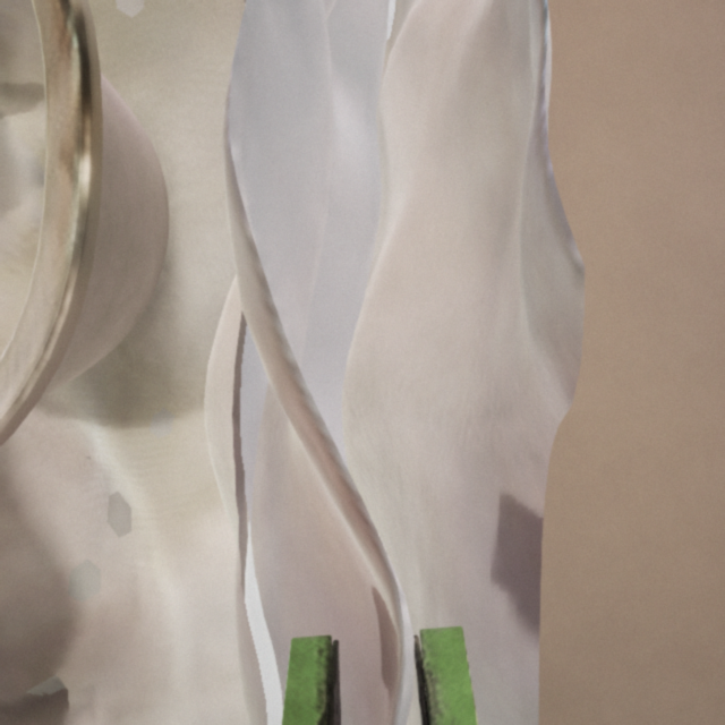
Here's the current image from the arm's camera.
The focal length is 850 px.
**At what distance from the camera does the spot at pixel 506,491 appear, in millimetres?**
210 mm

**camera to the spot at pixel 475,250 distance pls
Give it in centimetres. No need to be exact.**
25 cm

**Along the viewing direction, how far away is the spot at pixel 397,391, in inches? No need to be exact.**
11 in

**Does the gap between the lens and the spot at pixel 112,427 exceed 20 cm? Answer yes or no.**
yes

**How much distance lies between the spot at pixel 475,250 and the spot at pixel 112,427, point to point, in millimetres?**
299 mm

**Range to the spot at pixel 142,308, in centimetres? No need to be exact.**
46 cm

